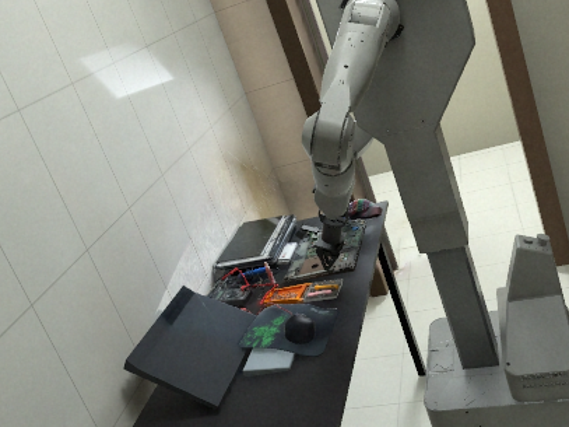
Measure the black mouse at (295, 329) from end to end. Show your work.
Real size ~ 8.6 cm
Edges: (284, 329), (314, 329)
Size in pixels = 314 - 284 = 30 px
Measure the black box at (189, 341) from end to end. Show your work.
Real size ~ 26.1 cm
Edges: (152, 326), (239, 363)
Size in pixels = sqrt((239 - 152)**2 + (363 - 326)**2) = 95 px
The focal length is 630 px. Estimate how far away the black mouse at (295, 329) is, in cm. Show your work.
Distance from the camera = focal length * real size / size in pixels = 630 * 8.6 / 30 = 180.6 cm
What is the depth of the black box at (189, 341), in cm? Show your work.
Distance from the camera = focal length * real size / size in pixels = 630 * 26.1 / 95 = 173.1 cm
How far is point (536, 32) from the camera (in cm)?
258.3
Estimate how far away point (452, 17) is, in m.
1.693
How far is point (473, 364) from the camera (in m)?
2.125
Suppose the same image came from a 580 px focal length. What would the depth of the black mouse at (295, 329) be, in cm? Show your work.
Distance from the camera = focal length * real size / size in pixels = 580 * 8.6 / 30 = 166.3 cm
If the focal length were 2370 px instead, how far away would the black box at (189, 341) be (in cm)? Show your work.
Distance from the camera = focal length * real size / size in pixels = 2370 * 26.1 / 95 = 651.1 cm
